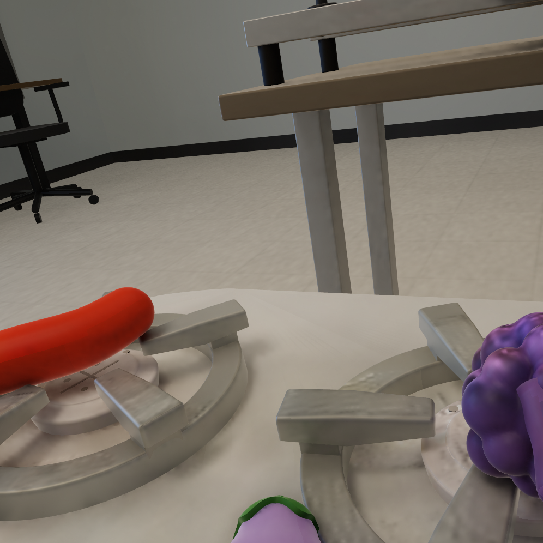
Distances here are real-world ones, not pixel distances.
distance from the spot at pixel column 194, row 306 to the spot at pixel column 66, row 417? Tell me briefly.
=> Best guess: 12.2 cm.
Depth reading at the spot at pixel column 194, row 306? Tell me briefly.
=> 32.4 cm.
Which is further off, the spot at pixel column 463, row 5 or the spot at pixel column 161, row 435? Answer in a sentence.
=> The spot at pixel column 463, row 5 is the farther one.
